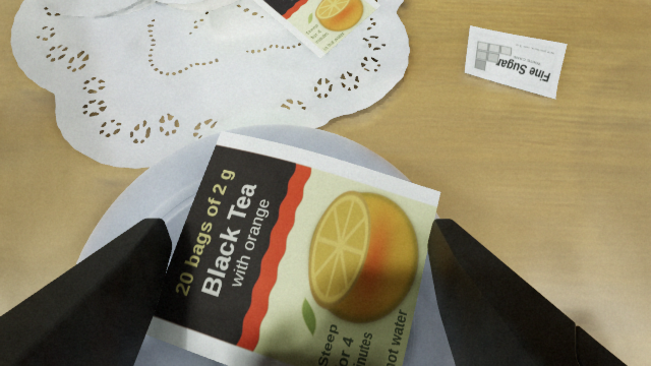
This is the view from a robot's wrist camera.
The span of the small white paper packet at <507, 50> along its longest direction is six centimetres.
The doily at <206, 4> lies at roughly twenty-two centimetres from the camera.
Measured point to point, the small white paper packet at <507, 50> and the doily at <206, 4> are nineteen centimetres apart.
